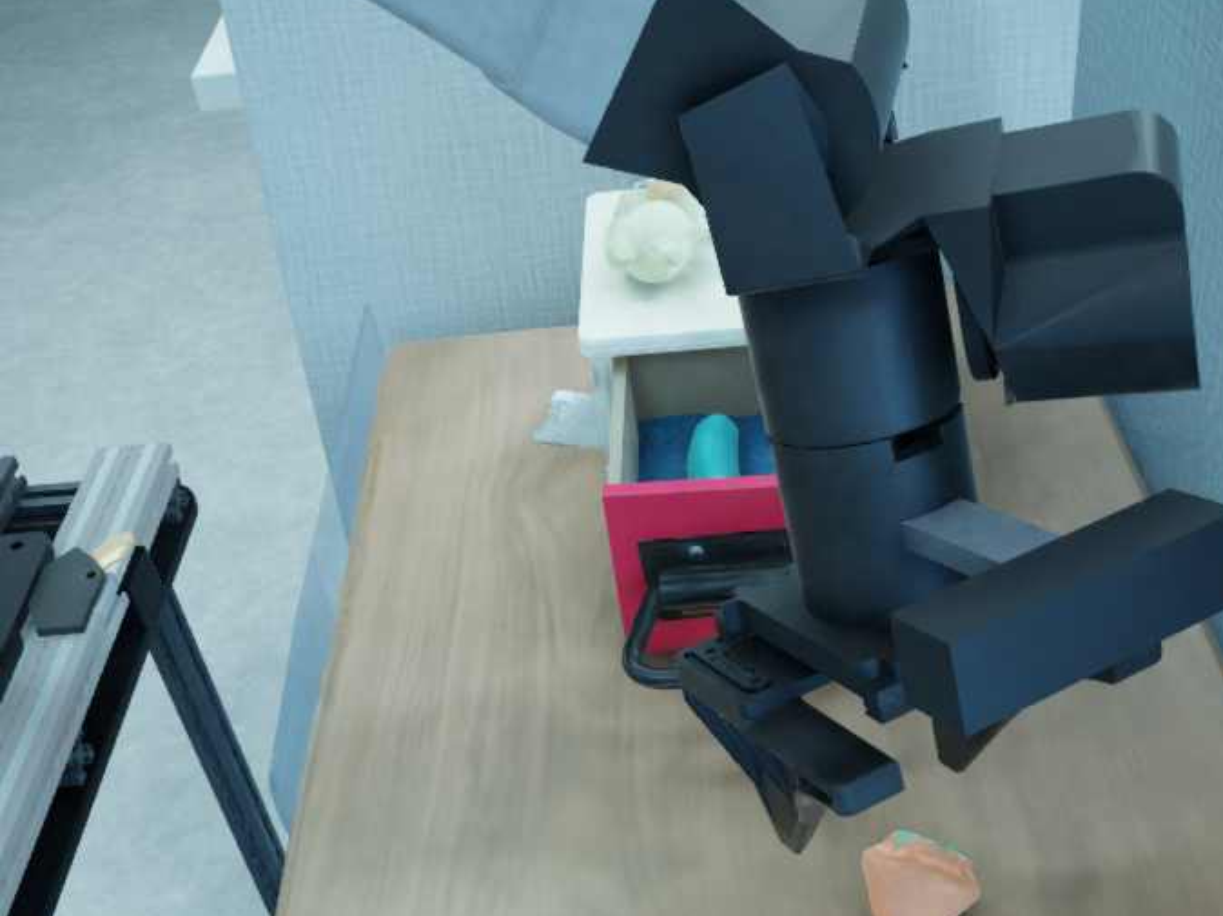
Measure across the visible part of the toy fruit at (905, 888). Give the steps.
Physical span: about 3.8 cm
Edge pixels: (869, 899), (972, 870)
Apparent span = sqrt((972 - 869)^2 + (899 - 870)^2) = 107 px
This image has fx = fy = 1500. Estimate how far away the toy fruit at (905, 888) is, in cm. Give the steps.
Depth = focal length * physical span / apparent span = 1500 * 3.8 / 107 = 53.3 cm
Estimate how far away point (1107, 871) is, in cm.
55.9
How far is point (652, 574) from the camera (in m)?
0.638
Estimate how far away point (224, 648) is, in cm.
170.0
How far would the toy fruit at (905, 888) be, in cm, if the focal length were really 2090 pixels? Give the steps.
Depth = focal length * physical span / apparent span = 2090 * 3.8 / 107 = 74.2 cm
